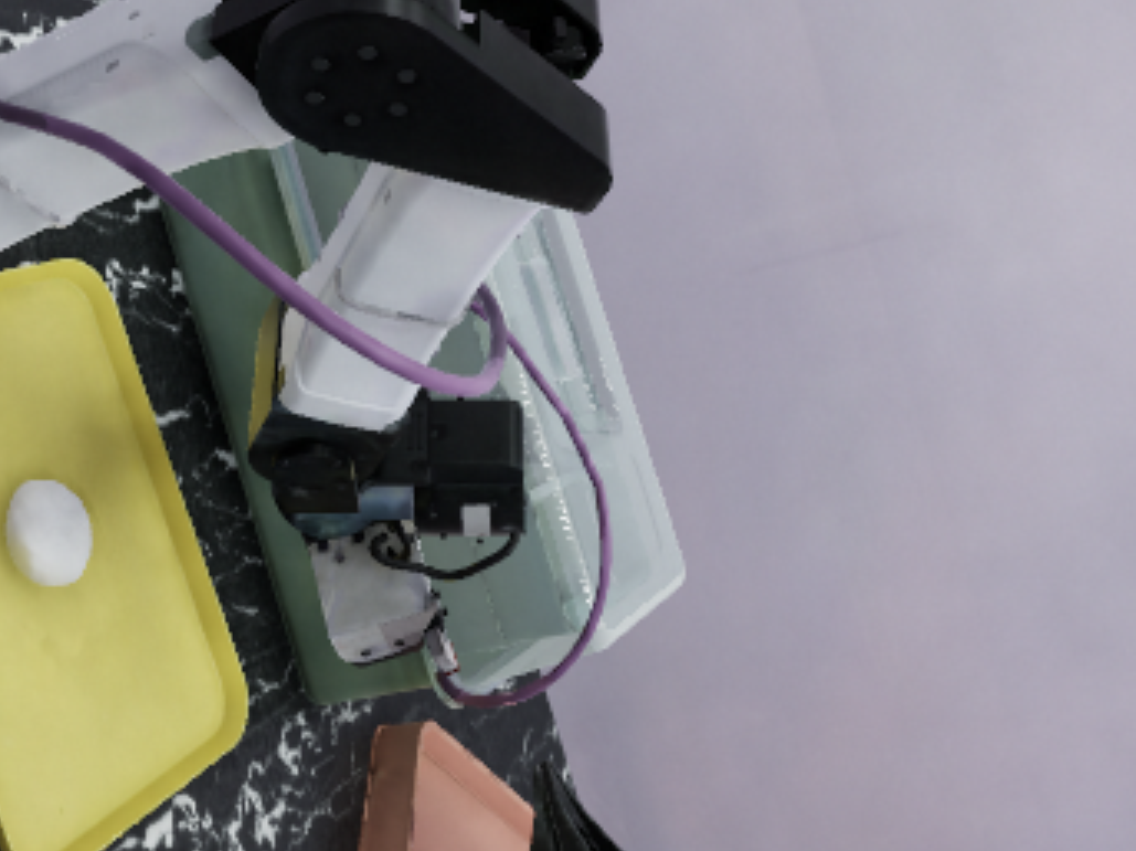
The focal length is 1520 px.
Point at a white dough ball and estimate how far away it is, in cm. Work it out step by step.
Location: (31, 524)
Endpoints: (49, 480), (49, 586)
Size in the image = 586 - 480 = 106 px
Actual size ~ 5.8 cm
Depth = focal length * actual size / size in the image = 1520 * 5.8 / 106 = 83.2 cm
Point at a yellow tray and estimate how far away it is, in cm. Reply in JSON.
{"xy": [4, 379], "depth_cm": 85.1}
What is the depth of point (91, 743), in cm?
82.2
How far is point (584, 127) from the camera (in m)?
0.482
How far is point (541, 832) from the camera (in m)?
0.930
